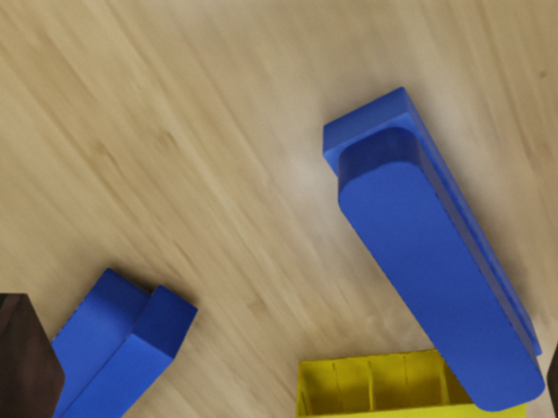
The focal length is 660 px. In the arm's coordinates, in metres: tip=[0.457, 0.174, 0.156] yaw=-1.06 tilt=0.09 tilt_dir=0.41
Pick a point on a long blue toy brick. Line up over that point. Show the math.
Long blue toy brick: at (390, 215)
Going straight down, the gripper lands at: (318, 26)
Offset right in the picture ≈ 0.023 m
Offset up in the picture ≈ -0.044 m
Picture right, in the arm's axes = (cos(yaw), sin(yaw)) = (cos(-1.06), sin(-1.06)) = (0.489, -0.872)
Picture up, in the arm's axes = (-sin(yaw), cos(yaw)) = (0.872, 0.489)
Move = offset right × picture right + offset up × picture up = 0.023 × (0.489, -0.872) + (-0.044) × (0.872, 0.489) = (-0.027, -0.042) m
New position = tip + move = (0.457, 0.174) + (-0.027, -0.042) = (0.430, 0.132) m
Distance to move = √((-0.027)² + (-0.042)²) = 0.050 m
Lined up to begin with (within 0.02 m)? 0.050 ≥ 0.02, so no
